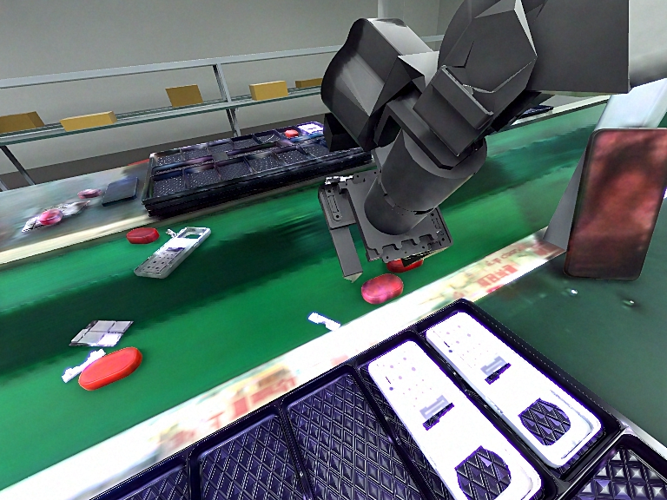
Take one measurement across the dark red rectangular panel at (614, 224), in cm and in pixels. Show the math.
Actual span ≈ 18.1 cm
Opposite edges: (604, 279), (634, 127)
Span in the image = √((634 − 604)² + (279 − 127)²) = 155 px
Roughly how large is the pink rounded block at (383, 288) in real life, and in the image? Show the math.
Actual span ≈ 5.8 cm
Opposite edges: (363, 296), (401, 281)
Span in the image = √((401 − 363)² + (296 − 281)²) = 41 px
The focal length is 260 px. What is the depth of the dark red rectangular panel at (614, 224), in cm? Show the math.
Depth = focal length × actual span / span in the image = 260 × 18.1 / 155 = 30.4 cm
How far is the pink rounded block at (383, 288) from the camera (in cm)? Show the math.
Depth = focal length × actual span / span in the image = 260 × 5.8 / 41 = 36.8 cm
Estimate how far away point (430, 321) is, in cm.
30.4
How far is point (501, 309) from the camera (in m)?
0.322
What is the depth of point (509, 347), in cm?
27.5
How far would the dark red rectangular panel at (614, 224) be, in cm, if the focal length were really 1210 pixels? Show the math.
Depth = focal length × actual span / span in the image = 1210 × 18.1 / 155 = 141.3 cm
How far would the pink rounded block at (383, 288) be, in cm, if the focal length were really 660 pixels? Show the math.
Depth = focal length × actual span / span in the image = 660 × 5.8 / 41 = 93.4 cm
